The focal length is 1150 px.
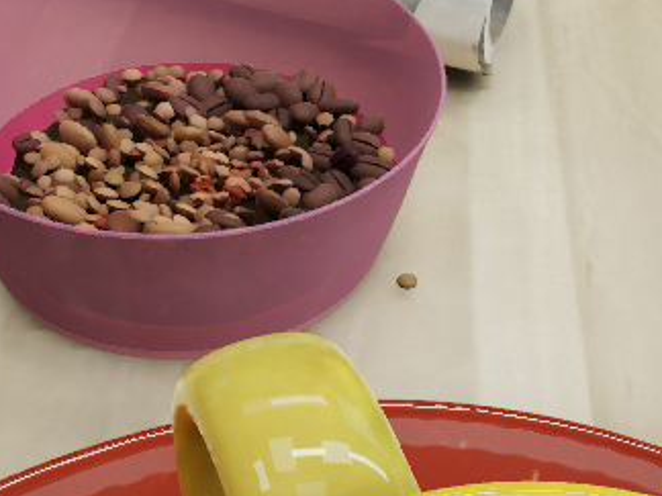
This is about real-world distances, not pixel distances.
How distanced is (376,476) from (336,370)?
0.01m

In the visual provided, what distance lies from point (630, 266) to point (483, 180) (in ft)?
0.16

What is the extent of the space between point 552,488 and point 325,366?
3.1 centimetres

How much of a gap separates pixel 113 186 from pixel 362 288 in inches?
2.58

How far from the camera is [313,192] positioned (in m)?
0.28

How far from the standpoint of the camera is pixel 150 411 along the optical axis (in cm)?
25.7

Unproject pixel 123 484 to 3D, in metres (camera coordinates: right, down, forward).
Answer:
(-0.036, 0.042, 0.213)

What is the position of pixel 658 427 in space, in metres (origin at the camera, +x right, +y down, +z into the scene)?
(0.074, 0.041, 0.255)

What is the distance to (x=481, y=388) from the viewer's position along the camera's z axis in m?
0.26

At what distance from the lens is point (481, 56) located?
0.35m

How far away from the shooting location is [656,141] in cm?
33.5

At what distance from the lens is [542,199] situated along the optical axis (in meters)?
0.31

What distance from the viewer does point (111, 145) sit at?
0.30 meters

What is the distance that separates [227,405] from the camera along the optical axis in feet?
0.42

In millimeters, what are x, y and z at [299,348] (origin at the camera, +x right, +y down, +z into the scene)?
(-3, 11, 134)

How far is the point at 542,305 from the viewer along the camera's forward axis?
0.929ft
